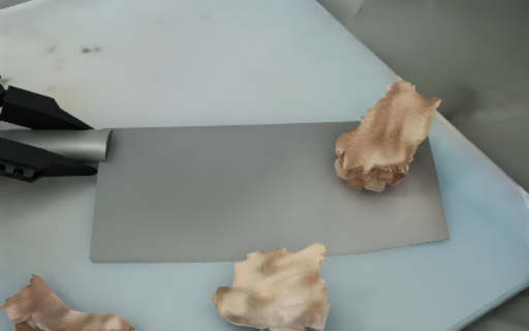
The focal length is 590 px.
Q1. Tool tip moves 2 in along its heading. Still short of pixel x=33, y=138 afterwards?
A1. Yes.

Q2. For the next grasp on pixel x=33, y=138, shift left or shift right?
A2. left

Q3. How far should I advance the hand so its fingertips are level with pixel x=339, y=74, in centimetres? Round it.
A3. 20

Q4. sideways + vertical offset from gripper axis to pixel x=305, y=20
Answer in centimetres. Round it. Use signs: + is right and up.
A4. 3, 17

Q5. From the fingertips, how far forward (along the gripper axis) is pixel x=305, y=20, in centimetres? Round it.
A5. 25

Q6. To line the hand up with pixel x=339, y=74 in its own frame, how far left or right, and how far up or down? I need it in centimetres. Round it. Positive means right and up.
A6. 5, 12

